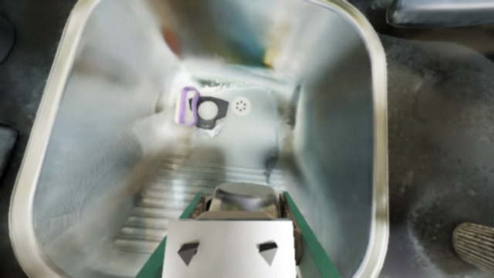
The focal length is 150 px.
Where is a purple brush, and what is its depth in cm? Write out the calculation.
Pixel: (180, 106)
Edges: (176, 105), (195, 107)
Apparent span = sqrt((195 - 176)^2 + (107 - 105)^2) = 19 px
True span: about 4.8 cm
Depth = focal length * true span / apparent span = 150 * 4.8 / 19 = 37.9 cm
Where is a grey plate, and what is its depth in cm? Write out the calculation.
Pixel: (211, 123)
Edges: (209, 128), (213, 97)
Apparent span = sqrt((213 - 209)^2 + (128 - 97)^2) = 31 px
True span: about 8.4 cm
Depth = focal length * true span / apparent span = 150 * 8.4 / 31 = 40.6 cm
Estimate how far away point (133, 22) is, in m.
0.25
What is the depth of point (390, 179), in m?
0.19
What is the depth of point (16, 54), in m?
0.19
